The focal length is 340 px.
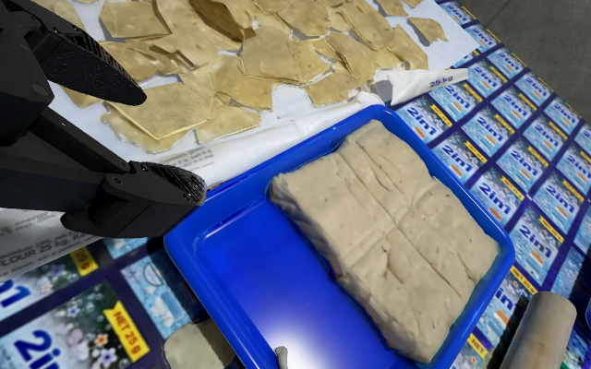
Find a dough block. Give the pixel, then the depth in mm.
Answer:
[394, 277], 334 mm

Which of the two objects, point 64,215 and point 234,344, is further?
point 234,344

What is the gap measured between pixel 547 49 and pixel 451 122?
0.747 m

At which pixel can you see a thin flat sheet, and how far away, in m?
(367, 18), 0.571 m

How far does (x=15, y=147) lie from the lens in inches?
4.38

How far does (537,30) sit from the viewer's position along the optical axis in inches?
39.10

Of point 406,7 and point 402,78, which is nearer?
point 402,78

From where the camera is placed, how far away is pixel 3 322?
23.3 cm

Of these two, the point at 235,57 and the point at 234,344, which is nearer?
the point at 234,344

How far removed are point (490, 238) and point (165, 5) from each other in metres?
0.483

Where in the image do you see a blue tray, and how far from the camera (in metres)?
[288,279], 0.316 metres

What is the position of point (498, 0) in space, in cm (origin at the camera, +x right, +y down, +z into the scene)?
(61.3, -55.7, 101.9)

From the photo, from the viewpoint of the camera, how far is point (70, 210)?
0.424ft

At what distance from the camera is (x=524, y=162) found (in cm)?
55.2

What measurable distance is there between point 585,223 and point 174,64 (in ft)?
2.114

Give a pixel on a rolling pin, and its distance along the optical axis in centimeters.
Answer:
(538, 343), 33.7 centimeters

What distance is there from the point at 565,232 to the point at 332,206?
0.400 meters

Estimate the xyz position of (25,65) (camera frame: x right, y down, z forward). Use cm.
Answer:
(-8.5, -3.8, 10.6)

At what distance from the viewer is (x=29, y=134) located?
4.74 inches

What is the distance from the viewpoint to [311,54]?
18.87 inches

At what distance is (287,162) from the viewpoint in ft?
1.138
